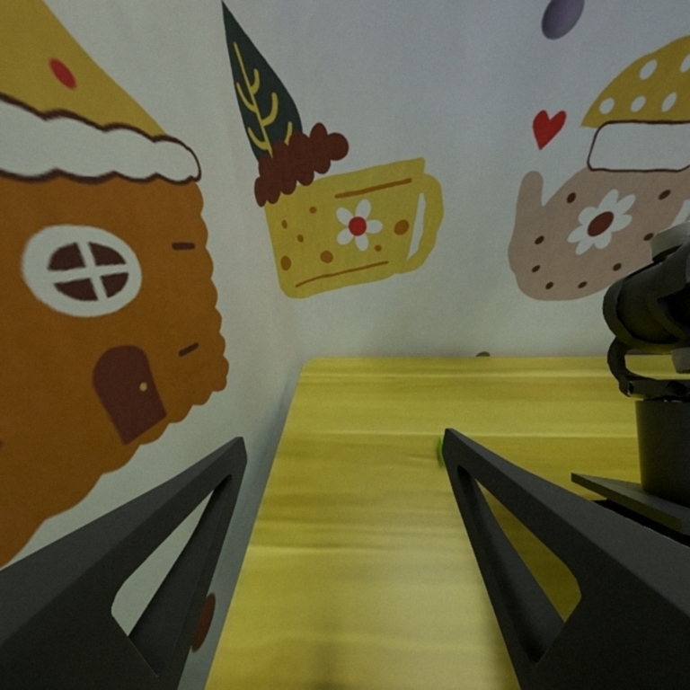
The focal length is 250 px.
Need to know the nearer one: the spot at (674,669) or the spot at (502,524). spot at (674,669)
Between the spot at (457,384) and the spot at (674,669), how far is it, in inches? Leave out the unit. 17.6
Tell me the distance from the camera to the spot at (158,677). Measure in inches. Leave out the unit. 2.4
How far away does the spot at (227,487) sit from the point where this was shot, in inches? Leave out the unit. 3.8
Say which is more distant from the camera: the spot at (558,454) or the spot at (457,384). spot at (457,384)
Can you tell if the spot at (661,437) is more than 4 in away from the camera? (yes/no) yes
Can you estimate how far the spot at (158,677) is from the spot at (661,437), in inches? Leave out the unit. 9.5
